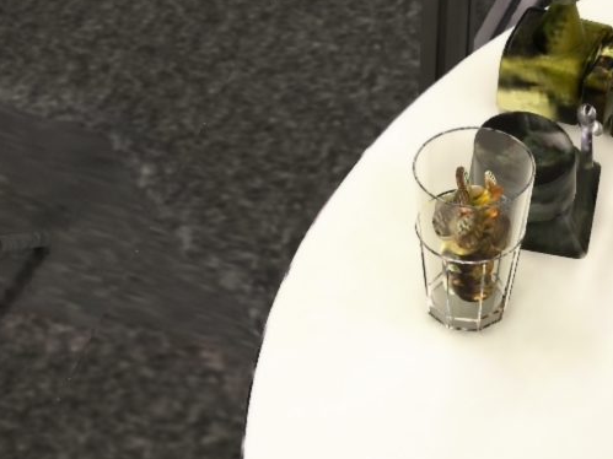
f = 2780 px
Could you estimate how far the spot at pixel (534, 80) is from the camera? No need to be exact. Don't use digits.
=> one hundred ninety-two centimetres
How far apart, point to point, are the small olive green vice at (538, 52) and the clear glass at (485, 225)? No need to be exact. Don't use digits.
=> twenty-five centimetres
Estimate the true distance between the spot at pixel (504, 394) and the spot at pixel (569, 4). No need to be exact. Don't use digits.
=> thirty centimetres
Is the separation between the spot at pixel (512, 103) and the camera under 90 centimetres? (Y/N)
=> N
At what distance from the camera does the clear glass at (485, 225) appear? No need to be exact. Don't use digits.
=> one hundred seventy-one centimetres
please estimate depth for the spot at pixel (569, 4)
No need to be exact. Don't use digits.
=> one hundred ninety centimetres
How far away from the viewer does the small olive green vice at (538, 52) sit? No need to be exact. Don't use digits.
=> one hundred ninety-two centimetres
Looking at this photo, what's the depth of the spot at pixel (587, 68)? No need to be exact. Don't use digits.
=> one hundred ninety-one centimetres
